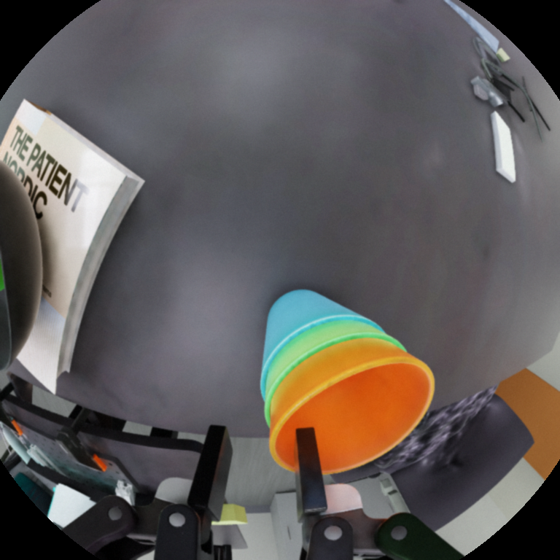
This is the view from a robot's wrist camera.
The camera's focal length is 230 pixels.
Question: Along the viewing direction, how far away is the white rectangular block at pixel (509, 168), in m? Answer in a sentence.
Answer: In this image, the depth of the white rectangular block at pixel (509, 168) is roughly 0.182 m.

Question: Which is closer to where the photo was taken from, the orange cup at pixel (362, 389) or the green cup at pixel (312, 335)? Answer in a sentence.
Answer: For the orange cup at pixel (362, 389) versus the green cup at pixel (312, 335), closer to the camera is the green cup.

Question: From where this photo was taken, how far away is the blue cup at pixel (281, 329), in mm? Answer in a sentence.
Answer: The camera is separated from the blue cup at pixel (281, 329) by 122 mm.

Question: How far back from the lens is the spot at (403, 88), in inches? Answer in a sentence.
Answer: The spot at (403, 88) sits 6.0 in from the camera.

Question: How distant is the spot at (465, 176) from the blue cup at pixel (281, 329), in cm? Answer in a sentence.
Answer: The vector from the blue cup at pixel (281, 329) to the spot at (465, 176) has a length of 27.1 cm.

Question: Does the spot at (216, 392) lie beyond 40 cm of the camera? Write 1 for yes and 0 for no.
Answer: 0

